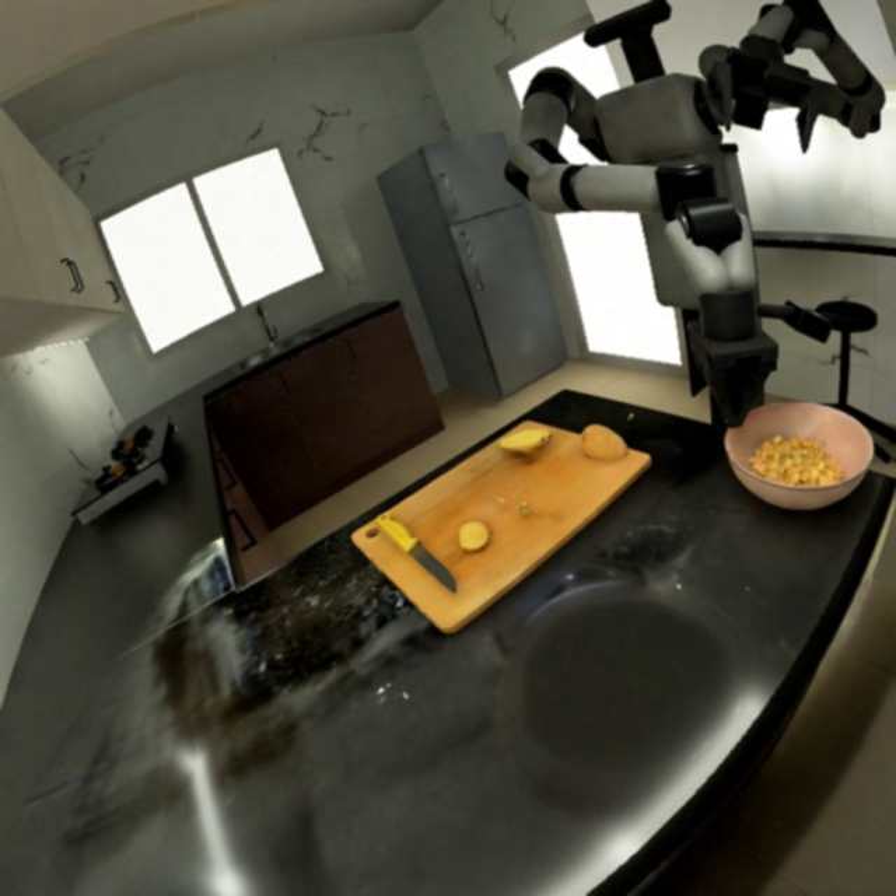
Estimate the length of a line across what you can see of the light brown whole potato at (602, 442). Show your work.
Physical span ≈ 5.5 cm
Edges: (581, 442), (624, 442)
Span in the image = 624 - 581 = 43 px
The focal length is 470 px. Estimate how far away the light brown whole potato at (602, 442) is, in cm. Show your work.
Depth = focal length * physical span / span in the image = 470 * 5.5 / 43 = 60.1 cm
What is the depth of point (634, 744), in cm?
26.7
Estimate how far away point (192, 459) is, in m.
1.20
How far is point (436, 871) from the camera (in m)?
0.22
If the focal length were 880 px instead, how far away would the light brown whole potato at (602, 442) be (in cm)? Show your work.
Depth = focal length * physical span / span in the image = 880 * 5.5 / 43 = 112.6 cm
